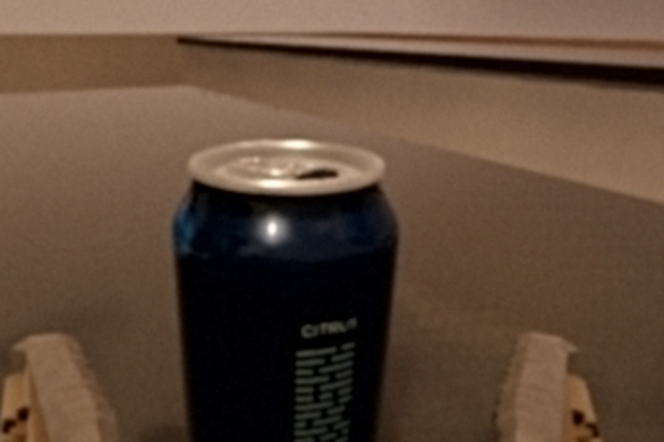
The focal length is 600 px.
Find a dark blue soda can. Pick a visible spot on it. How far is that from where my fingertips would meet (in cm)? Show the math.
Where the fingertips would meet: at (292, 350), depth: about 19.0 cm
Dark blue soda can: at (314, 362), depth: about 15.9 cm
Forward = object depth - fingertip depth = 15.9 - 19.0 = -3.1 cm
Right of the fingertips: about 0.5 cm
Down from the fingertips: about 0.1 cm
Straight-line distance = sqrt(forward^2 + right^2 + down^2) = sqrt((-3.1)^2 + 0.5^2 + 0.1^2) = 3.1 cm
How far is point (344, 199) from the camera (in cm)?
15.0
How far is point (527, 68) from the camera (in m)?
1.303
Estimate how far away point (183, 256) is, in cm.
16.1
